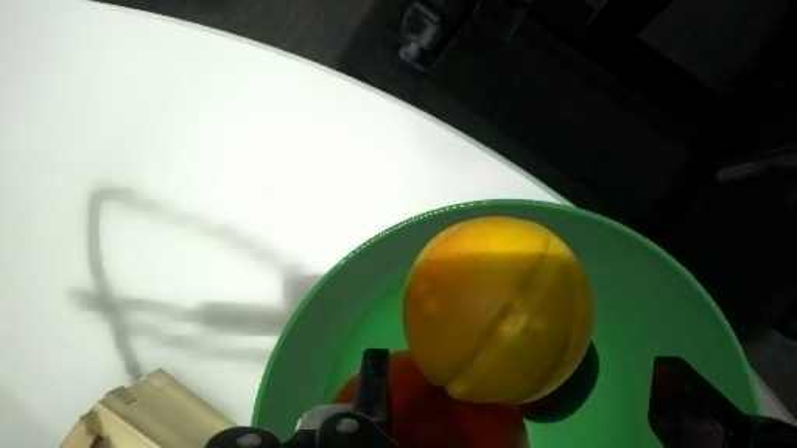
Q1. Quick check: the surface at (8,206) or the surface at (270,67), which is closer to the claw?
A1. The surface at (270,67).

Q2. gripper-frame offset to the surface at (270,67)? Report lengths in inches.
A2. 4 in to the left / 4 in up / 4 in forward.

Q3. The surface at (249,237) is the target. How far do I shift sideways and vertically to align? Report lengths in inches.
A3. 4 in to the left / 1 in up.

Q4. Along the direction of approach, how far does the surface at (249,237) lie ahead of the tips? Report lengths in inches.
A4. 4 in.

